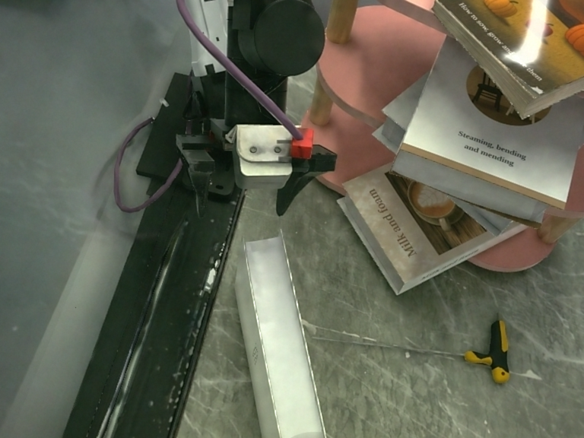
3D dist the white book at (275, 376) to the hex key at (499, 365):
32 cm.
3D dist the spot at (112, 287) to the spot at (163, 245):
8 cm.
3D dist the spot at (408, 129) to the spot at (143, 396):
43 cm.
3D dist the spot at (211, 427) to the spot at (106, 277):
23 cm.
